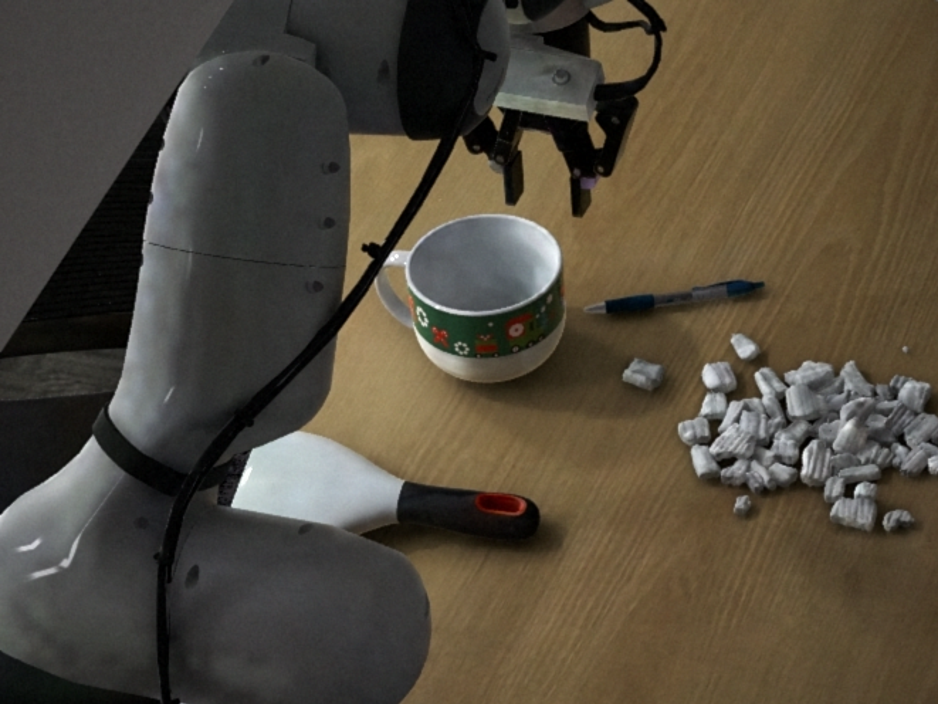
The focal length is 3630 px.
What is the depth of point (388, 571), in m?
1.933
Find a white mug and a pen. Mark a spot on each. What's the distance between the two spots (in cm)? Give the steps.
White mug: at (453, 276), depth ≈ 282.3 cm
Pen: at (659, 298), depth ≈ 283.0 cm
Gap across the image ≈ 16.1 cm
Depth gap = 283.0 - 282.3 = 0.7 cm
Distance = √(gap across the image² + depth gap²) = √(16.1² + 0.7²) = 16.1 cm
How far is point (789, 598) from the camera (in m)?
2.590
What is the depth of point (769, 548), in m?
2.629
